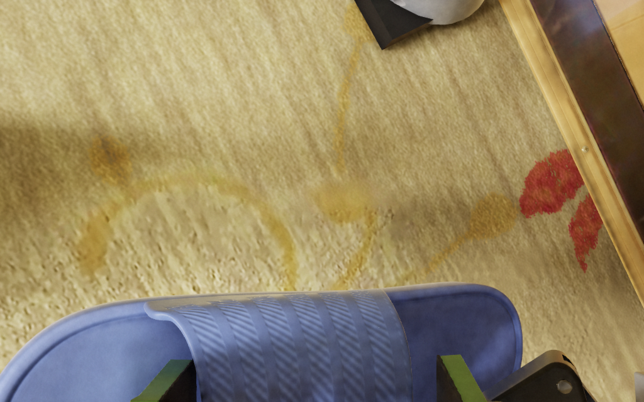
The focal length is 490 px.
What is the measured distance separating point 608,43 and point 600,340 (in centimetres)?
31.9

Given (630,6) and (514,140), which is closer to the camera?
(514,140)

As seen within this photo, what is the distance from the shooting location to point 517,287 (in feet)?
1.541

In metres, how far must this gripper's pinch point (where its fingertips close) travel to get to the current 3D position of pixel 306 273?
0.223

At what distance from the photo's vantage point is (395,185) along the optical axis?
0.443 meters

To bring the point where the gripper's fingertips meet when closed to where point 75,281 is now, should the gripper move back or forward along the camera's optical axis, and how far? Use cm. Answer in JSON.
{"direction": "forward", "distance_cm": 17.1}

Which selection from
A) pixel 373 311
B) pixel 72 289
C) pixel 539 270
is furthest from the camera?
pixel 539 270

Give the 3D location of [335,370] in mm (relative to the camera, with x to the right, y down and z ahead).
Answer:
(5, 57, 164)

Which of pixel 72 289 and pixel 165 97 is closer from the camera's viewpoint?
pixel 72 289

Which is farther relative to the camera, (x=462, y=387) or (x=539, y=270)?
(x=539, y=270)

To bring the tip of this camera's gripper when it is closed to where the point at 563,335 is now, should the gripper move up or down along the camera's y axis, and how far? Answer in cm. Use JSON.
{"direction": "down", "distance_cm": 6.3}

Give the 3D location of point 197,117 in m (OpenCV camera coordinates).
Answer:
(-0.101, -0.068, 0.398)

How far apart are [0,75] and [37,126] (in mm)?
45

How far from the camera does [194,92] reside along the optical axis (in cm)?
40.0

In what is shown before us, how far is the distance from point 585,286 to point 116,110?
0.466 meters

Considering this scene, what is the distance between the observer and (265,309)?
17.1 cm

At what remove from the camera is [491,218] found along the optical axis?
0.470 m

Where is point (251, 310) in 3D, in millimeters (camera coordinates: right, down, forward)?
(-24, 38, 170)

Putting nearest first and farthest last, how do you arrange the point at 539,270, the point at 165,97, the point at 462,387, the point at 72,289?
the point at 462,387 < the point at 72,289 < the point at 165,97 < the point at 539,270

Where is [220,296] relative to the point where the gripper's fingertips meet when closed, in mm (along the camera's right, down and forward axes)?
(-37, -32, 3)

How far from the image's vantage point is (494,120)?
0.483 meters

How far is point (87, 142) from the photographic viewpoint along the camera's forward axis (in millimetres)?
371

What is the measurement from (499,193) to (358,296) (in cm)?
33.2

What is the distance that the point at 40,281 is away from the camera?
1.154 feet

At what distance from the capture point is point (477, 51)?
0.486 meters

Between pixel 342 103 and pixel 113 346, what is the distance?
0.313 metres

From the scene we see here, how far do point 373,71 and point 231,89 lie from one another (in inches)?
5.19
